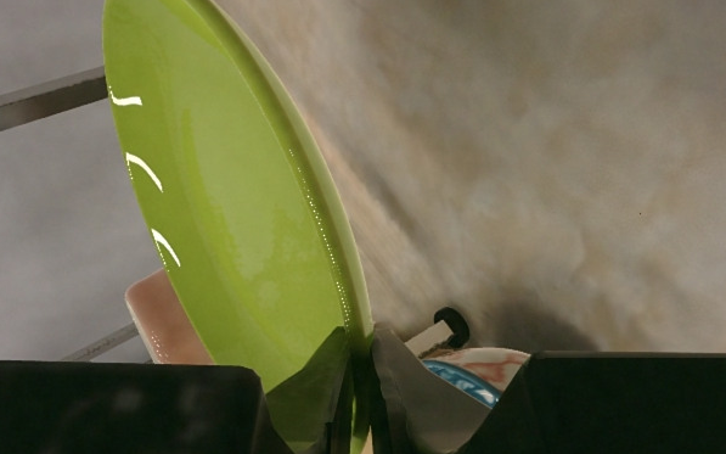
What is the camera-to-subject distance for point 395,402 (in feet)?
0.248

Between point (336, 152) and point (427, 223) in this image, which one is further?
point (336, 152)

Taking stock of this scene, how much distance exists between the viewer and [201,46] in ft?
0.485

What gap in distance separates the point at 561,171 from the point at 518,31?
54mm

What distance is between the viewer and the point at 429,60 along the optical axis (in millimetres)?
244

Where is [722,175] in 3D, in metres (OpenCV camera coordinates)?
(0.106, -0.015, 0.161)

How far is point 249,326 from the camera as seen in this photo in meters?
0.208

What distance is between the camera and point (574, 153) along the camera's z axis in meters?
0.201

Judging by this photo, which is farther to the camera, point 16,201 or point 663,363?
point 16,201

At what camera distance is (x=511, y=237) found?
0.807 feet

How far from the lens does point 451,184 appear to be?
266mm

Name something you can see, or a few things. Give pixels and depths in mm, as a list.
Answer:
- silver dish rack [93, 82]: 351 mm

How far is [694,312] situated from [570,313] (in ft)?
0.178

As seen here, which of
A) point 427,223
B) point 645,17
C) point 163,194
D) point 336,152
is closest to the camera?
point 645,17

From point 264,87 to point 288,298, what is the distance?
0.085 metres

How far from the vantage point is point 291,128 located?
0.324 ft

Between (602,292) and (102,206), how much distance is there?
2.017 feet

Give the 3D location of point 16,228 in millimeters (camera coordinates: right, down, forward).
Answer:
(-394, 1, 611)
